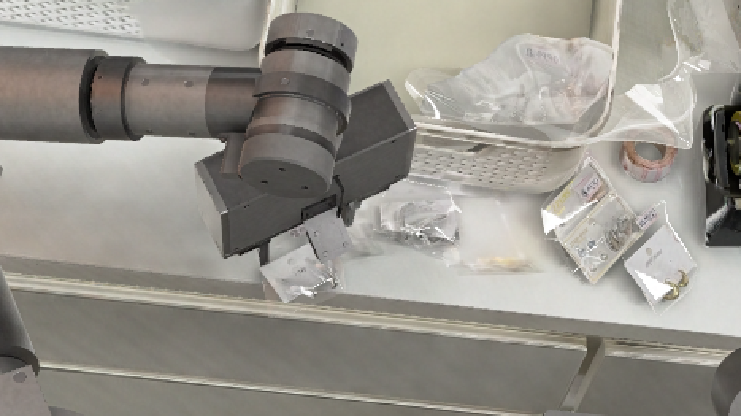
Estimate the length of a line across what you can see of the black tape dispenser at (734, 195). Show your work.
True size ≈ 11.8 cm
Edges: (729, 104), (737, 247)
Apparent size = √((737 - 729)² + (247 - 104)²) = 143 px
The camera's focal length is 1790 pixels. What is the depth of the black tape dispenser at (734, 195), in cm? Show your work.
Depth = focal length · true size / apparent size = 1790 · 11.8 / 143 = 147.7 cm
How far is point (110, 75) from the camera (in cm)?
109.5
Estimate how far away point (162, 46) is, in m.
1.506
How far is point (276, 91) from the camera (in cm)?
106.2
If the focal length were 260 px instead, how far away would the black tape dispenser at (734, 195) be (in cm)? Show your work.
Depth = focal length · true size / apparent size = 260 · 11.8 / 143 = 21.5 cm
